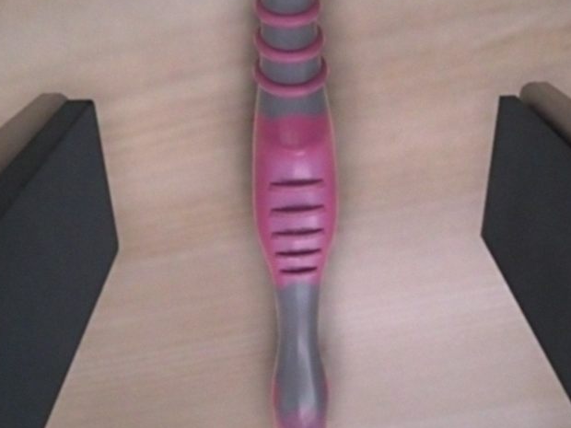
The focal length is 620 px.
Give me the depth of the point at (180, 4).

3.3 inches

I wonder if the point at (215, 237) is further away from the camera than the point at (278, 71). Reply YES or NO.

YES

Given the point at (234, 398) and the toothbrush at (304, 163), return the one closer to the camera.

the toothbrush at (304, 163)

State how much farther from the camera the point at (221, 172) is than the point at (360, 0).

0.8 inches

